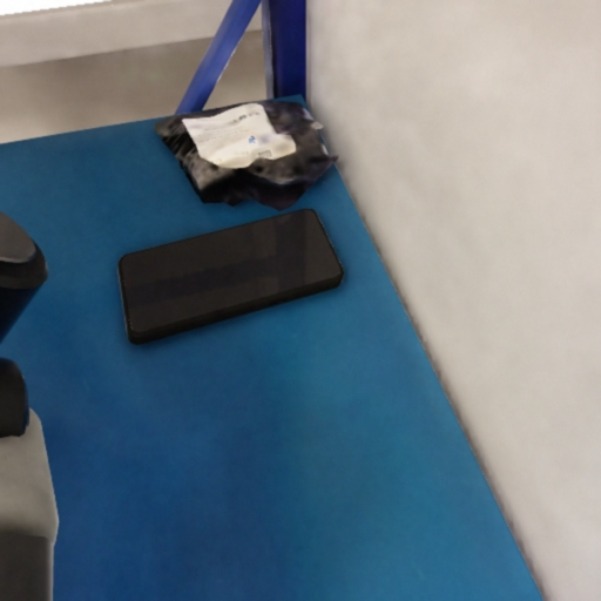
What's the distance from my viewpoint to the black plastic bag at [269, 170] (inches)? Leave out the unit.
17.2

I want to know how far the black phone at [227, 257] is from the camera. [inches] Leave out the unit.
16.4

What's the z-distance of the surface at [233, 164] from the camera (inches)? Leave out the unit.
17.3

